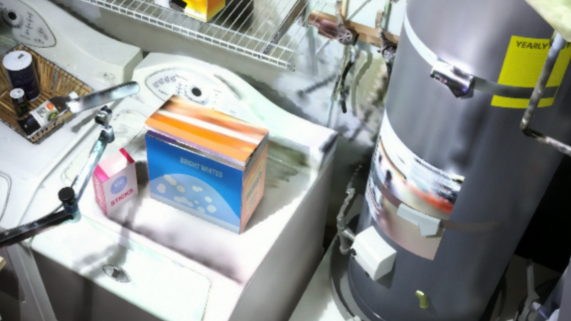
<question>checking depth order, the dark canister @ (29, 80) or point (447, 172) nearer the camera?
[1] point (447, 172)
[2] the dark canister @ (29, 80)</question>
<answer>1</answer>
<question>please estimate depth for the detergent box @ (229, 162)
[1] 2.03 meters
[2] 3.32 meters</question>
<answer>1</answer>
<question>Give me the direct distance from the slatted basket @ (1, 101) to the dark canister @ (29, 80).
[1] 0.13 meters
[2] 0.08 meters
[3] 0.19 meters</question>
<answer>1</answer>
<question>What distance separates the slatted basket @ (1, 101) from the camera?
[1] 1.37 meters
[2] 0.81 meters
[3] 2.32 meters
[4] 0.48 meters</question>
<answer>3</answer>
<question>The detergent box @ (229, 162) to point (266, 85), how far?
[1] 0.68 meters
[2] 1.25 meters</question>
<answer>1</answer>
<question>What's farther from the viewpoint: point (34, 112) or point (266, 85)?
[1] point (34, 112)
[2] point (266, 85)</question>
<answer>2</answer>
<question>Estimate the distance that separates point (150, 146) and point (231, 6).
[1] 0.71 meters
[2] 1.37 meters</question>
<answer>1</answer>
